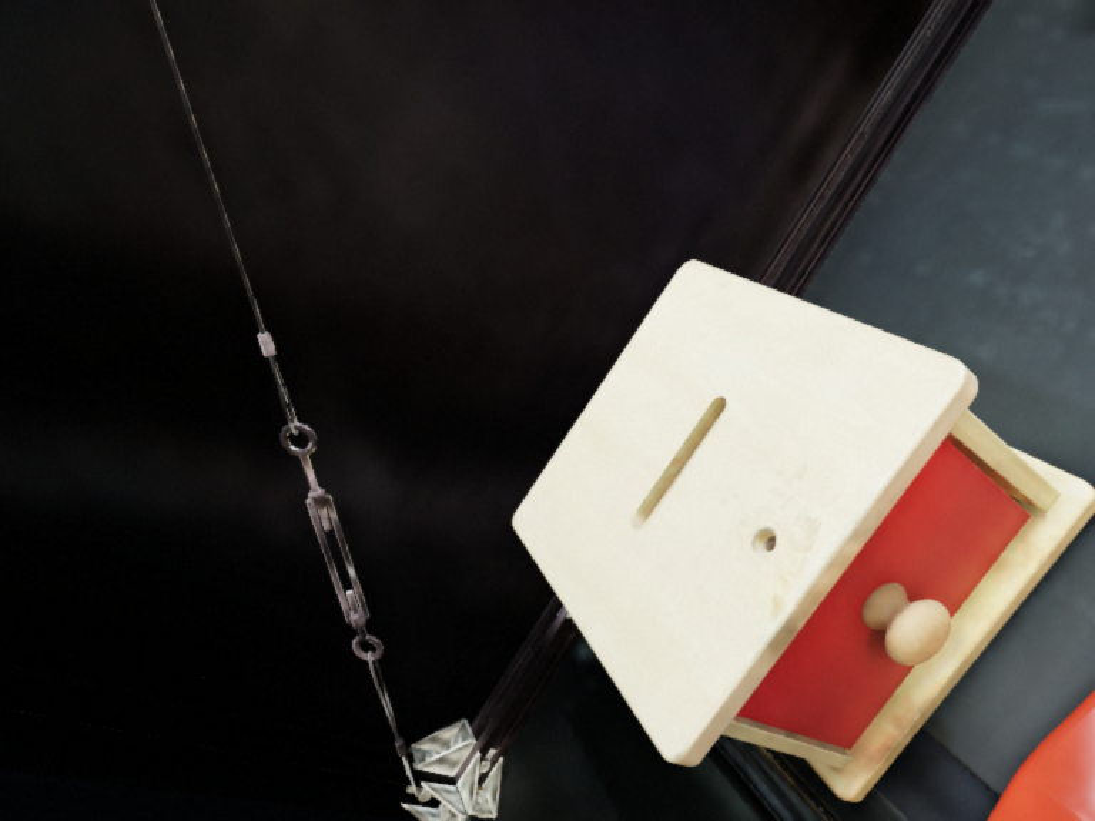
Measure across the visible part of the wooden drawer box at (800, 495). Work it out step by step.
Real size ≈ 14.9 cm
Opposite edges: (630, 707), (922, 346)
Size in the image = sqrt((922 - 630)^2 + (707 - 346)^2) = 464 px
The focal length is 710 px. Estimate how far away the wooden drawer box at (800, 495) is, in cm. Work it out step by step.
Depth = focal length * real size / size in the image = 710 * 14.9 / 464 = 22.8 cm
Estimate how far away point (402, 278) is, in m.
0.338
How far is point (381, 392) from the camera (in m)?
0.353
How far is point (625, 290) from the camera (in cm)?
39.0
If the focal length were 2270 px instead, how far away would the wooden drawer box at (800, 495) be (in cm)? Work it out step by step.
Depth = focal length * real size / size in the image = 2270 * 14.9 / 464 = 72.9 cm
